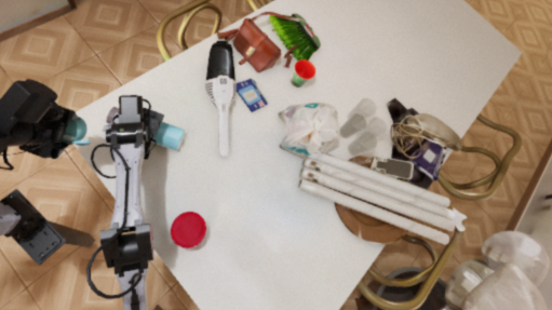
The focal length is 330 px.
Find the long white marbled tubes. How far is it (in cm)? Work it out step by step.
Location: (412, 228)
Opposite edges: (299, 182), (449, 240)
Span in pixels = √((449 - 299)² + (240 - 182)²) = 161 px
True span ≈ 57.1 cm
Depth = focal length · true span / span in pixels = 330 · 57.1 / 161 = 117.0 cm
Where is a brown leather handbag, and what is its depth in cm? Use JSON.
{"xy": [261, 61], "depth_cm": 126.9}
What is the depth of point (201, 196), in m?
1.057
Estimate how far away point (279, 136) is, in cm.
121.5
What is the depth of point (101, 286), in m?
1.493
